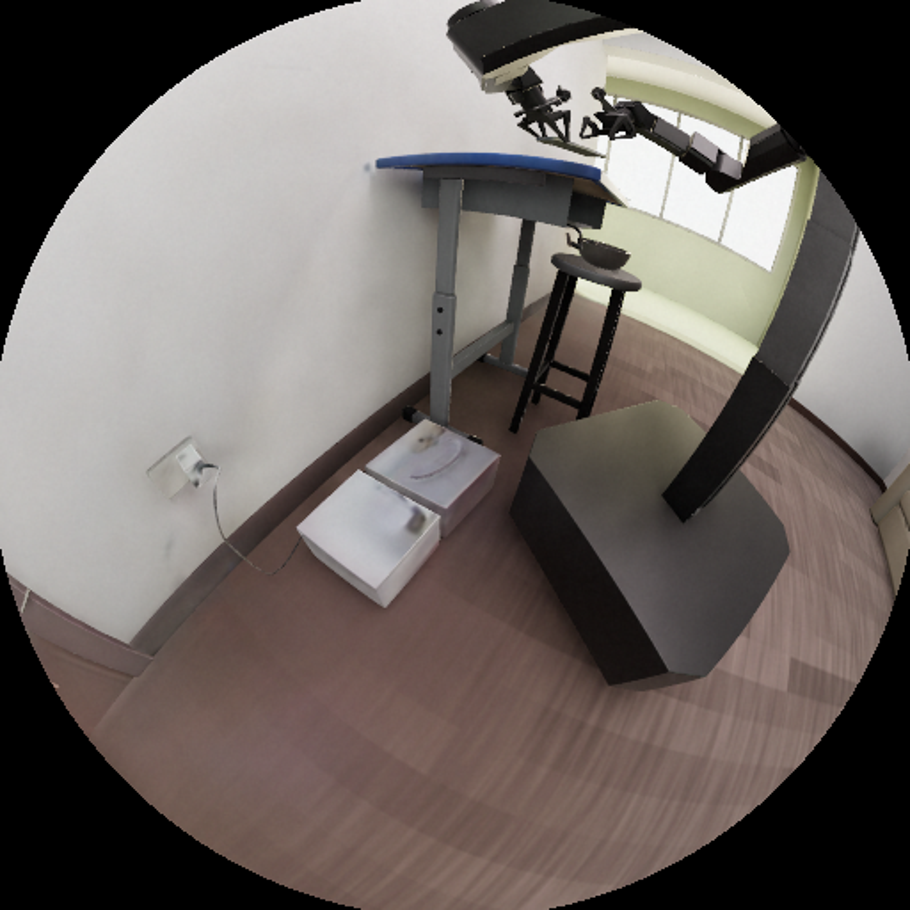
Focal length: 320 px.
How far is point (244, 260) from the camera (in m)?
0.391
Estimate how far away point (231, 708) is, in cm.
41.4
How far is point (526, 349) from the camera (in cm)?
148.2
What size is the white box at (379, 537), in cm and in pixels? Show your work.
Real size ~ 25.9 cm
Edges: (329, 497), (419, 569)
Apparent size = sqrt((419 - 329)**2 + (569 - 497)**2) = 115 px
